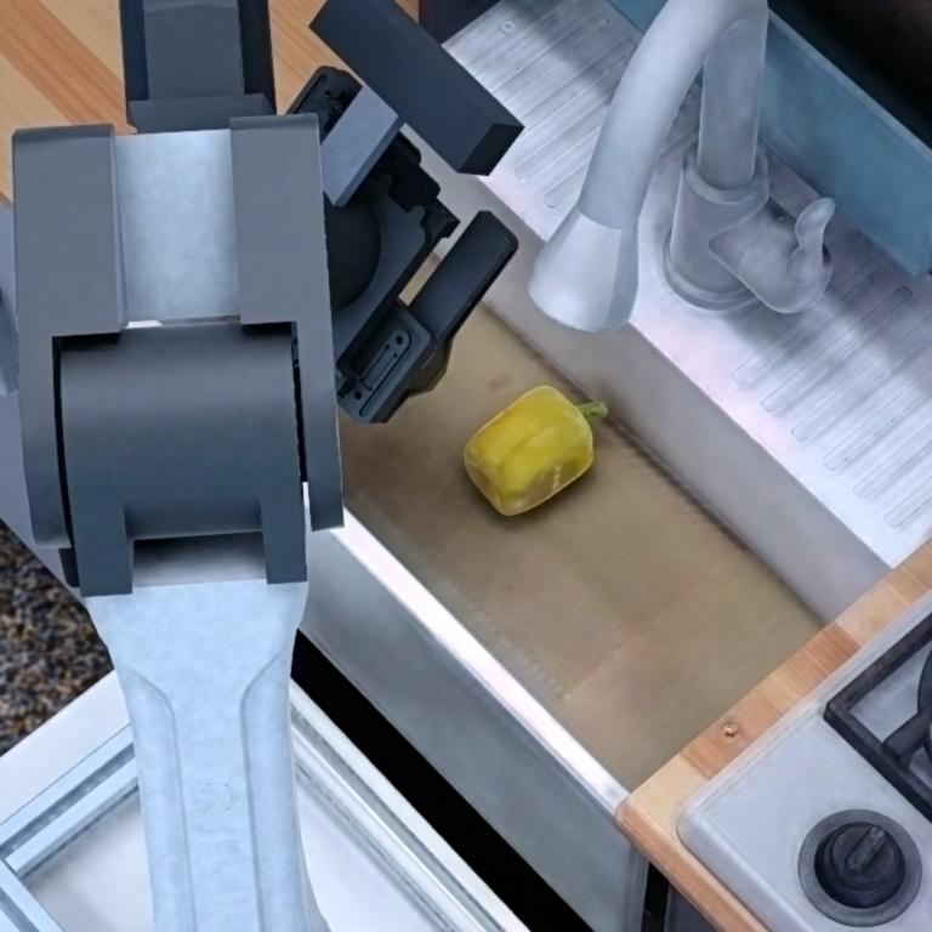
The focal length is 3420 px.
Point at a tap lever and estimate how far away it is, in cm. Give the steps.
Position in the image: (780, 273)
Edges: (771, 224), (828, 281)
Size in pixels = sqrt((828 - 771)**2 + (281 - 224)**2) = 81 px
Physical size ~ 3.5 cm
Distance = focal length * physical size / size in pixels = 3420 * 3.5 / 81 = 147.8 cm
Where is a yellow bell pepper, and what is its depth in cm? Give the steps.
Position in the image: (538, 438)
Edges: (480, 490), (594, 402)
Size in pixels = sqrt((594 - 480)**2 + (490 - 402)**2) = 144 px
Physical size ~ 6.5 cm
Distance = focal length * physical size / size in pixels = 3420 * 6.5 / 144 = 154.4 cm
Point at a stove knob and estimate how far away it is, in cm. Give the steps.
Position in the image: (864, 870)
Edges: (814, 865), (904, 865)
Size in pixels = 904 - 814 = 90 px
Physical size ~ 3.6 cm
Distance = focal length * physical size / size in pixels = 3420 * 3.6 / 90 = 136.8 cm
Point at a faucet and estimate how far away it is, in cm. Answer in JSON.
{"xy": [570, 262], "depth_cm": 128.8}
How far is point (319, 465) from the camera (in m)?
0.976
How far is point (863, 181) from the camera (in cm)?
140.7
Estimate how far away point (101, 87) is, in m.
1.524
